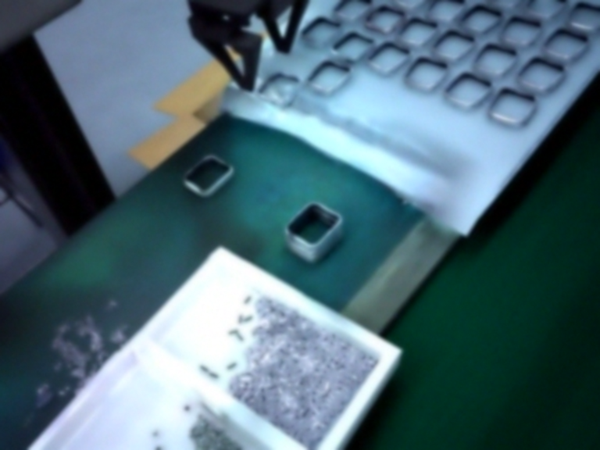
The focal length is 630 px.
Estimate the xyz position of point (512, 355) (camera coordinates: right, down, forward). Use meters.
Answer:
(0.170, 0.105, 0.504)

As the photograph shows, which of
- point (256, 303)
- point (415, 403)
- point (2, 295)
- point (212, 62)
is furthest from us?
point (212, 62)

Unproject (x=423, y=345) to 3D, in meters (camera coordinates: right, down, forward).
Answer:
(0.101, 0.099, 0.518)

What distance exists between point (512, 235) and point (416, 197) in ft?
0.31

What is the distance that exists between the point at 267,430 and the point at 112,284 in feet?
0.71

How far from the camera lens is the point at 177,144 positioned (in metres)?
1.19

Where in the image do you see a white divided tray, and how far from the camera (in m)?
[128,394], 0.500 m

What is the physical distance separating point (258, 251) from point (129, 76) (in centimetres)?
149.2

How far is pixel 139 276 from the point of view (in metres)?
0.58

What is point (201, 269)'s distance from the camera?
548mm

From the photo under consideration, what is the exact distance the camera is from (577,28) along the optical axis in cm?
67.2

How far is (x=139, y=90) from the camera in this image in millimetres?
1867

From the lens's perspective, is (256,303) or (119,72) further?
(119,72)

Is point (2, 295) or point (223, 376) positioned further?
point (2, 295)

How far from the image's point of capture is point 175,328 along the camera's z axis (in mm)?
534

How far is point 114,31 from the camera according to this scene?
6.833ft

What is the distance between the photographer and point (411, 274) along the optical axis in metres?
0.55

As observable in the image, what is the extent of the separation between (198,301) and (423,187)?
226mm
